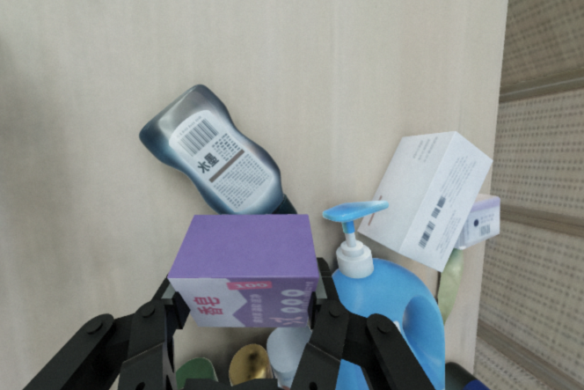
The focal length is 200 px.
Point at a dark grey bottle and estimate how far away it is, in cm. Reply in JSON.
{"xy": [205, 158], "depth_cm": 14.3}
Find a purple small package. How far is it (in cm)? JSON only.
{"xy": [213, 275], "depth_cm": 8.9}
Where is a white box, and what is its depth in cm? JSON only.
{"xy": [416, 193], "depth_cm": 18.8}
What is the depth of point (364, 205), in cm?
18.2
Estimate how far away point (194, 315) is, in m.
0.12
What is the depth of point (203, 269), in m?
0.09
